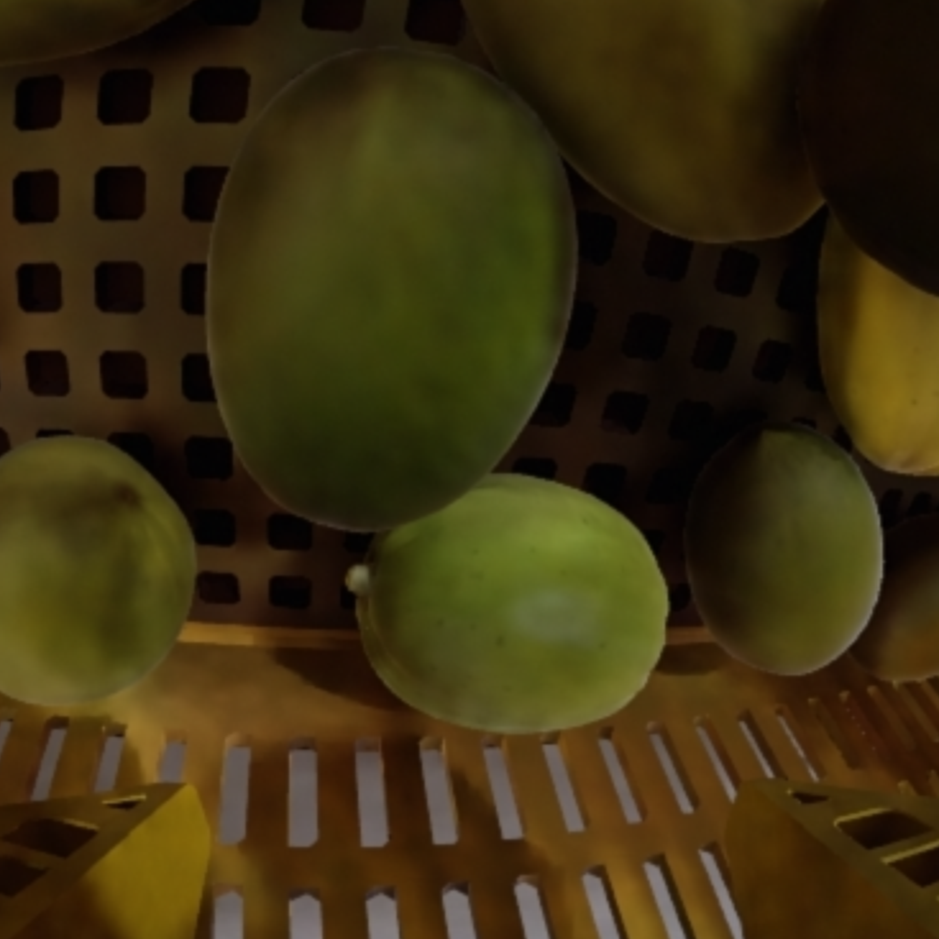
If we only count the gripper's forward direction, how far is the green mango seen at x=507, y=648 from the fingertips? About 1 inch
Along the gripper's pointing direction, would the mango seen at x=62, y=587 lie beyond a 1 inch advance? (Y/N) N
The mango seen at x=62, y=587: how far above or below the gripper axis, as the wrist camera sees it? Up: 1 inch
